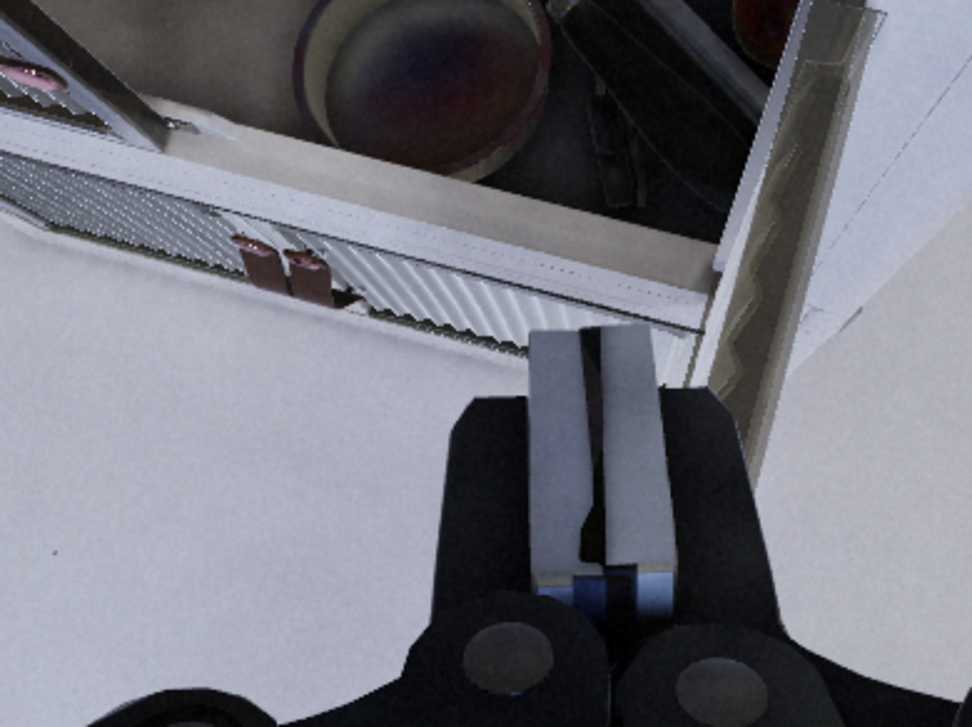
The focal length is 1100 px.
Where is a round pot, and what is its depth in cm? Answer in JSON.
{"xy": [367, 46], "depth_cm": 41.2}
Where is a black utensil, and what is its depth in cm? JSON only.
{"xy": [651, 98], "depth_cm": 37.2}
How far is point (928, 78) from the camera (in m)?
0.17
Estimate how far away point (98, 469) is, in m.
0.66
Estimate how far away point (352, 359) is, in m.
0.67
